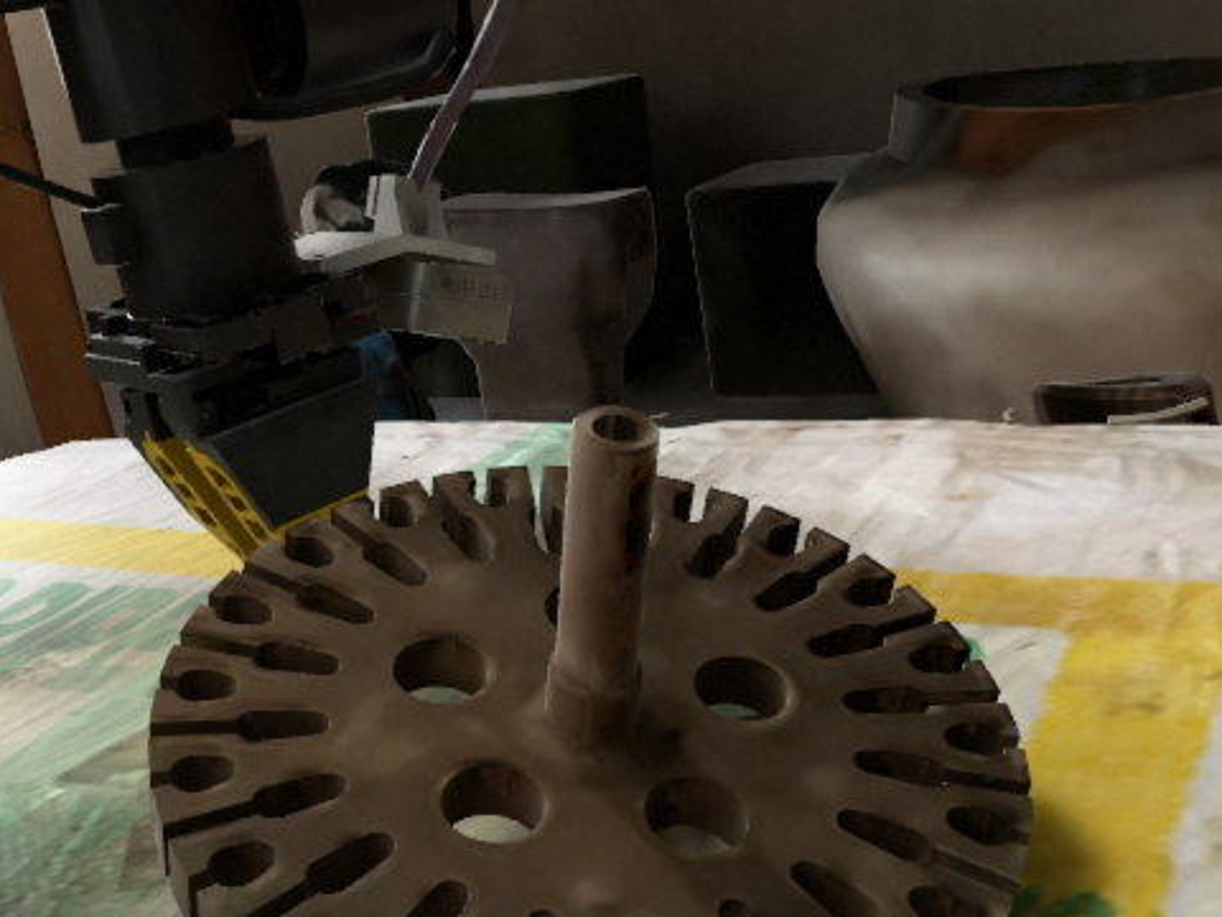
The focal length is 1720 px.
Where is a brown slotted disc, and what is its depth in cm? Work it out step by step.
Pixel: (319, 742)
Edges: (165, 661), (982, 661)
Apparent span = 982 - 165 = 817 px
Actual span: about 17.2 cm
Depth = focal length * actual span / apparent span = 1720 * 17.2 / 817 = 36.2 cm
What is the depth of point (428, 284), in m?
0.57
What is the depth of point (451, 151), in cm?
114.7
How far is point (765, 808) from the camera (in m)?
0.32
